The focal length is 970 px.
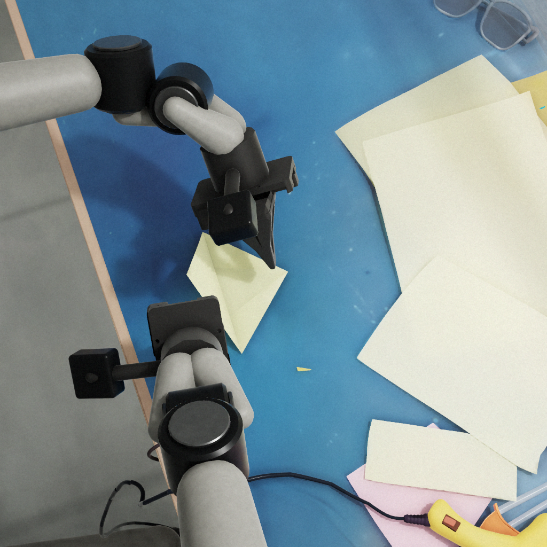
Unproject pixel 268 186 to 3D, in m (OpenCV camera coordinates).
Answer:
(-0.005, -0.084, 0.935)

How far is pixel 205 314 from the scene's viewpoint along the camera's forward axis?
882 millimetres

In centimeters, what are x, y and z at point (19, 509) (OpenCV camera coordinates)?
(-44.1, 41.0, 168.5)

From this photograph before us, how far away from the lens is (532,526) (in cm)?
92.9

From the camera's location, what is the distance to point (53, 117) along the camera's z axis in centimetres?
89.6

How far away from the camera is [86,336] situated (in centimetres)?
182.2

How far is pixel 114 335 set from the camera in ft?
5.986

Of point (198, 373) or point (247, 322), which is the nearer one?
point (198, 373)

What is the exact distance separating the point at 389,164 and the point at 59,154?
0.380 metres

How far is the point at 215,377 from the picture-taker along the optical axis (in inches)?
31.88

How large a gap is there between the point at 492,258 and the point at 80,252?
3.403 ft

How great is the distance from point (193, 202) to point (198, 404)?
11.14 inches

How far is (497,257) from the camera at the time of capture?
1061mm

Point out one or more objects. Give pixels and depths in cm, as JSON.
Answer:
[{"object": "black power cord", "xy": [142, 491], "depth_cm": 103.3}, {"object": "eyeglasses", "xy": [505, 30], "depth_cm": 118.9}, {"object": "pale yellow paper sheet", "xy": [487, 469], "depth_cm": 96.8}]

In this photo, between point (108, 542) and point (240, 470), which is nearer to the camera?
point (240, 470)

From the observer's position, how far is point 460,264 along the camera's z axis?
1059 mm

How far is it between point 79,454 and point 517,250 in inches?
38.12

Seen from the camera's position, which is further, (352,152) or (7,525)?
(7,525)
